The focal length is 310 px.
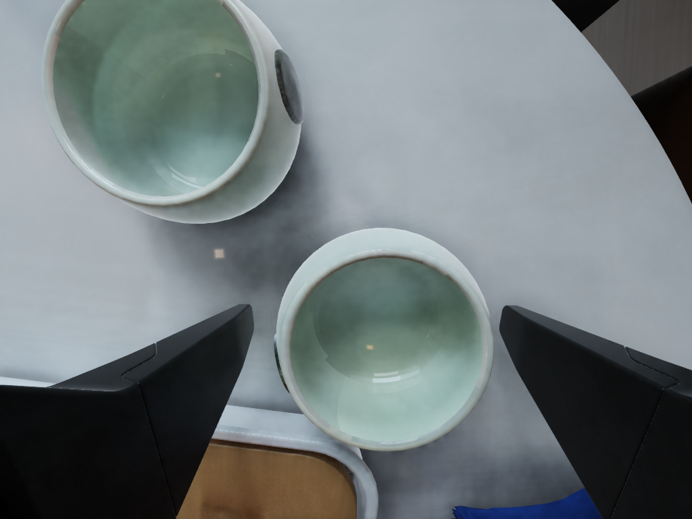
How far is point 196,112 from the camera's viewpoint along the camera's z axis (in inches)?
4.46

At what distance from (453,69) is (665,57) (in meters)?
1.105

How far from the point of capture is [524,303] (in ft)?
0.401

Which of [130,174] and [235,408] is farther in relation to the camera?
[235,408]

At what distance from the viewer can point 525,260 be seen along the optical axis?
0.394 feet

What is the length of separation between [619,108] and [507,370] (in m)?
0.105

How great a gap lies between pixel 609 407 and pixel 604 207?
0.268ft

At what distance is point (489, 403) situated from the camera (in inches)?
5.03

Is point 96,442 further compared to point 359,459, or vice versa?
point 359,459

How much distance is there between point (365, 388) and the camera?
0.117m

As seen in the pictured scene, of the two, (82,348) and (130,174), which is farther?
(82,348)

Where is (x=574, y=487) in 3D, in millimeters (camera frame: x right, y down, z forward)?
(95, 95, 131)

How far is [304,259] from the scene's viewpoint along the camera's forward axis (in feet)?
0.403

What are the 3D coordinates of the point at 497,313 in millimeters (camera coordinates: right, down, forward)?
(59, 21, 123)

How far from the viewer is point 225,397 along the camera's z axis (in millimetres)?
90

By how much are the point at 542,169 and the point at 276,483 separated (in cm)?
14.7

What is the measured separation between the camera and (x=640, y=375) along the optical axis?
0.061 metres
